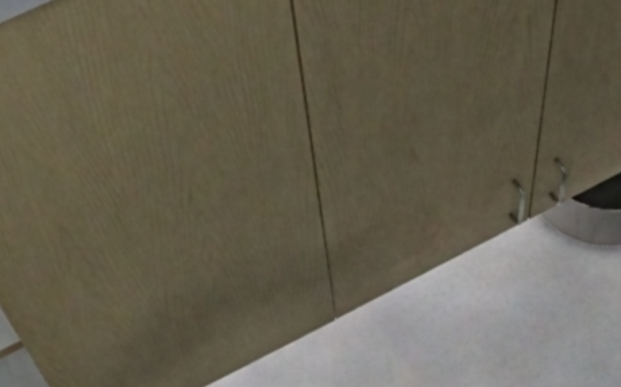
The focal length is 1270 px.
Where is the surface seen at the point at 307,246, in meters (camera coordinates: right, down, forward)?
(-0.005, 0.077, 1.860)

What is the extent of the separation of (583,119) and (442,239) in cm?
29.3

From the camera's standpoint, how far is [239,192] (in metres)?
1.676

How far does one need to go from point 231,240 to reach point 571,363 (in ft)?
2.912

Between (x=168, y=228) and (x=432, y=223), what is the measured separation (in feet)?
1.669

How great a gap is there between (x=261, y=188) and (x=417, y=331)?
2.696 feet

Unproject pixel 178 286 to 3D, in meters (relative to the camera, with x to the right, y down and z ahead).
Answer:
(-0.184, 0.130, 1.772)

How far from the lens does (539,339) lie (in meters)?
2.389

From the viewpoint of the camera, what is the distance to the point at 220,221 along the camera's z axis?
170.5 centimetres

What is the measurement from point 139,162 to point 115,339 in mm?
366

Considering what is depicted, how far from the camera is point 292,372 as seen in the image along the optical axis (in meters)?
2.392

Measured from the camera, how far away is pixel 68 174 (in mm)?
1480

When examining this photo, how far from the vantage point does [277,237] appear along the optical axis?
180.4cm

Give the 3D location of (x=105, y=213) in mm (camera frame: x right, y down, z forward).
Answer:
(-252, 25, 1569)

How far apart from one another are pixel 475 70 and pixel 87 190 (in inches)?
22.15

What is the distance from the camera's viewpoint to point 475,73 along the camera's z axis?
1.743 meters

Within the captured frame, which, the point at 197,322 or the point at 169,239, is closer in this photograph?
the point at 169,239

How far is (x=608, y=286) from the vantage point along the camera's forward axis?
8.008ft

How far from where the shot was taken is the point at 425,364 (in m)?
2.379
